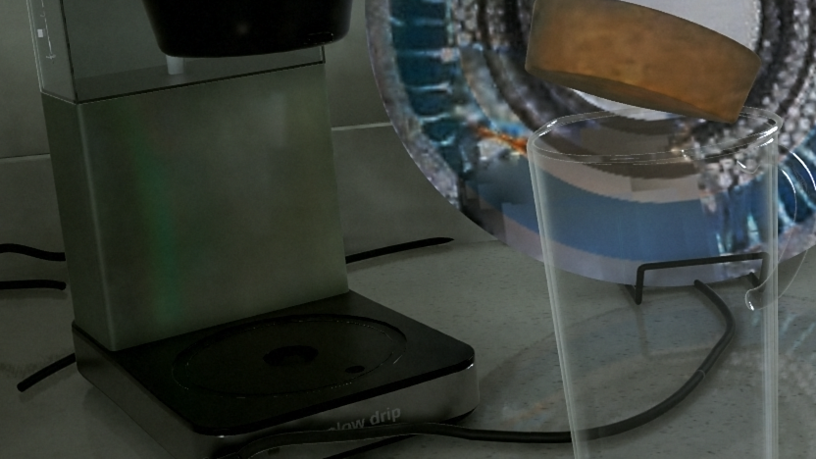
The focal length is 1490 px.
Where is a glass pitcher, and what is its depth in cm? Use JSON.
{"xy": [665, 356], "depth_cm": 67.0}
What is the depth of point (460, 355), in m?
0.846
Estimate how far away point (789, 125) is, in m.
1.098
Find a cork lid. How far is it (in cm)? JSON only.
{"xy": [677, 59], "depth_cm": 63.5}
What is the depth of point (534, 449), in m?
0.806
